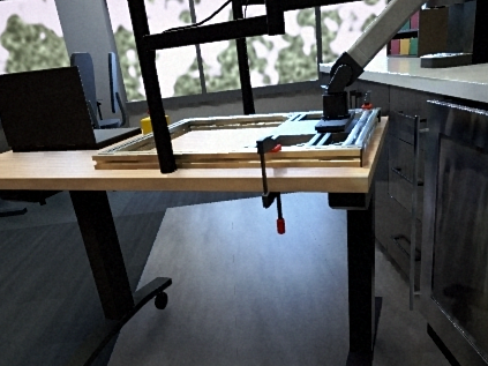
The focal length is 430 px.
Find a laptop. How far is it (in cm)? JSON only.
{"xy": [67, 126], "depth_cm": 127.6}
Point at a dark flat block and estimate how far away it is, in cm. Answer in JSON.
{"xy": [452, 61], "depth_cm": 149.1}
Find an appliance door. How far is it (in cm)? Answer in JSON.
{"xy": [479, 293], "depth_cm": 108.1}
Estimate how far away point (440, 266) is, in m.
1.285
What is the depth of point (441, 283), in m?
1.292
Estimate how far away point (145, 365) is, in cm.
152.5
